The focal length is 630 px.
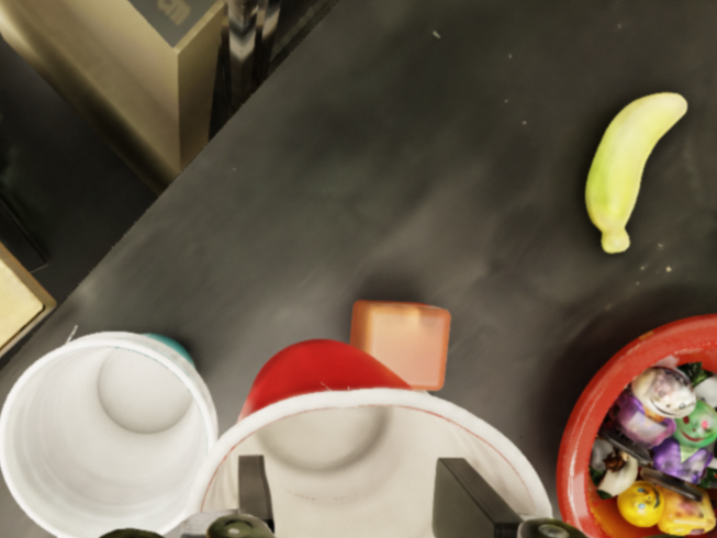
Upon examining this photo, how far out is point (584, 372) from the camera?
17.35 inches

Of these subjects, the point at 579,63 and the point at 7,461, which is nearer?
the point at 7,461

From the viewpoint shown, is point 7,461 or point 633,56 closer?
point 7,461

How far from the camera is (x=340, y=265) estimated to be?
0.408m

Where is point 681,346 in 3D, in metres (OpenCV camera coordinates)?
(0.174, 0.046, 0.394)

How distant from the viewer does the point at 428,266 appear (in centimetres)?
41.8

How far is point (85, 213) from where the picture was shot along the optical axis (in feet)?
3.473

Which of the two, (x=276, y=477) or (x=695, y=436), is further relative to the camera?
(x=695, y=436)

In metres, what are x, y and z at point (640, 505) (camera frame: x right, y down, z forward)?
(0.170, 0.149, 0.423)

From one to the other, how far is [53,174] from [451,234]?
34.41 inches

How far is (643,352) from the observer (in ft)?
1.280

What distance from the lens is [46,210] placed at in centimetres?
104.5

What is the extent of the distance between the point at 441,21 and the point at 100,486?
334 mm

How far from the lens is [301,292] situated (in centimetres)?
40.4

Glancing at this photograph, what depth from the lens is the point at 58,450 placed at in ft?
0.954

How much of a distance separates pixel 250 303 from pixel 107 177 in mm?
786

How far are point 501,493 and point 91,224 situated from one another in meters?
1.045
